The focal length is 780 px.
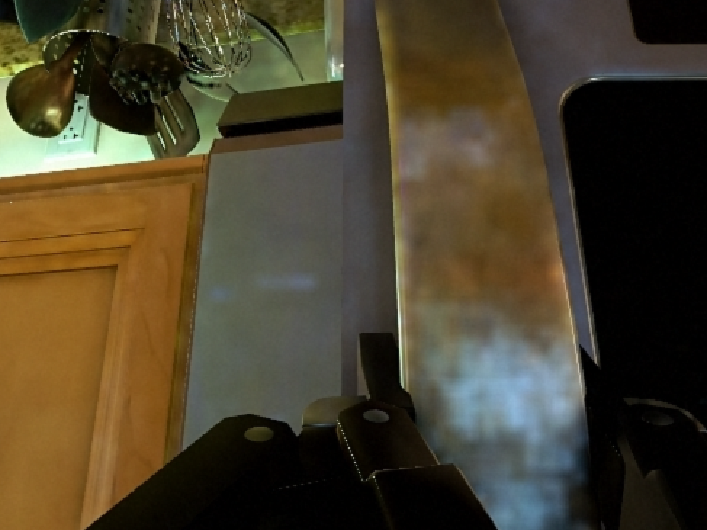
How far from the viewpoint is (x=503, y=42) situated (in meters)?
0.201

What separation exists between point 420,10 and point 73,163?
0.801 meters

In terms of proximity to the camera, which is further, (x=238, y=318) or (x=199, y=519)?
(x=238, y=318)

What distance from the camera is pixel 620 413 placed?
0.128 meters

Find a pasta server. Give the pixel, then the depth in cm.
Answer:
(148, 82), 78.6 cm

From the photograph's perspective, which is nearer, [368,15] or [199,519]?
[199,519]

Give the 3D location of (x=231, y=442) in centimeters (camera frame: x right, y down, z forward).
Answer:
(-1.8, 2.6, 11.4)

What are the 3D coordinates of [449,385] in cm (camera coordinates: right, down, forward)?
(1.7, 2.1, 13.8)

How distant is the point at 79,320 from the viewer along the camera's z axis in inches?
18.08

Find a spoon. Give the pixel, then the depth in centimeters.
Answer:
[42,109], 88.0 centimeters

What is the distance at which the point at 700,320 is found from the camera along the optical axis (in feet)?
0.628

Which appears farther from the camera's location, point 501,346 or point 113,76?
point 113,76

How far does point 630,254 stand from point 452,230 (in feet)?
0.221

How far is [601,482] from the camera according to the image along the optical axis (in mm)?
134

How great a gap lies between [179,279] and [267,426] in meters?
0.337

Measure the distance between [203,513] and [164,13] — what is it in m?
0.973

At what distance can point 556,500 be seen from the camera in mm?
131

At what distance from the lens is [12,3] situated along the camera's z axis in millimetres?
1014

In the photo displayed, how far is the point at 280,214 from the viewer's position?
1.189ft
